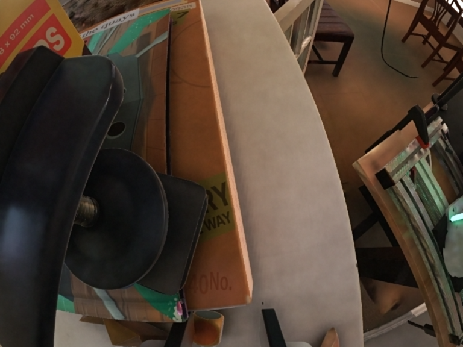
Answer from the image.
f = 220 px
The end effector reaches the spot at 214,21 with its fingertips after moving 0.02 m to the left, 0.26 m up and 0.11 m forward.
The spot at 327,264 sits 0.13 m from the camera.
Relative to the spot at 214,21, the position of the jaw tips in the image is lower.
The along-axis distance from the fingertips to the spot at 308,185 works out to 0.05 m.
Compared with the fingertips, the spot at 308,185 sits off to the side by 0.06 m to the right.
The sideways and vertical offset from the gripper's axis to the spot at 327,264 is 0.07 m to the right and 0.02 m up.
